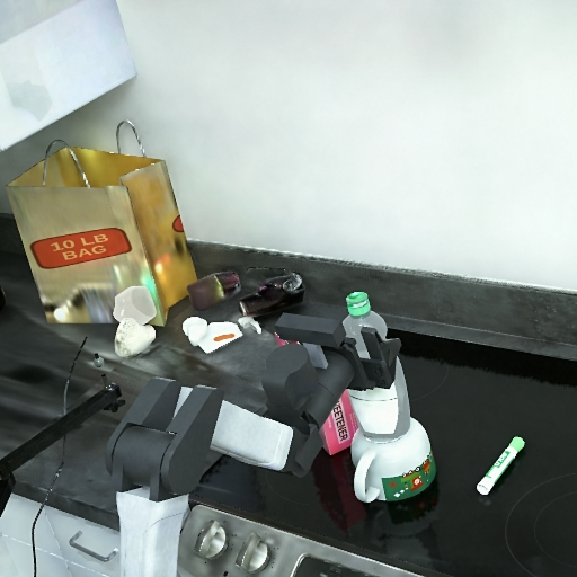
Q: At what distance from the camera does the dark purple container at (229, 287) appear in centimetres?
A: 230cm
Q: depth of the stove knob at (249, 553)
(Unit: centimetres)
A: 164cm
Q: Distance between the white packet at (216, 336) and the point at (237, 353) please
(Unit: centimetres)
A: 6cm
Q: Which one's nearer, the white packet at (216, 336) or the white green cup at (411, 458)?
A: The white green cup
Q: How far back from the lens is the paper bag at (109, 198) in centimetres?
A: 218cm
